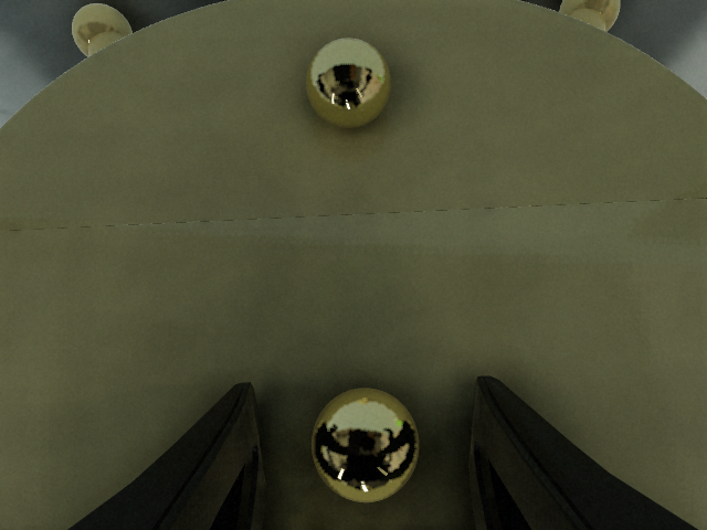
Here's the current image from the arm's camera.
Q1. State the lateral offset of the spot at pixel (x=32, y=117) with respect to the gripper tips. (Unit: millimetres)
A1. left 84

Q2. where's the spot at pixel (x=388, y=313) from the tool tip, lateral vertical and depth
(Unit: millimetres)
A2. right 6, up 10, forward 18

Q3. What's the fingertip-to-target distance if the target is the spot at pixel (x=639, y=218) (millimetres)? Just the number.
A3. 78

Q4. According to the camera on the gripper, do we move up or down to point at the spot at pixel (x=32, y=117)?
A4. up

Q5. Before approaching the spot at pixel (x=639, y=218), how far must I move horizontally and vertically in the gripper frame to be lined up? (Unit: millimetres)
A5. right 66, up 26

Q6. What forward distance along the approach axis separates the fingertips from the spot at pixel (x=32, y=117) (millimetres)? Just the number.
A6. 59

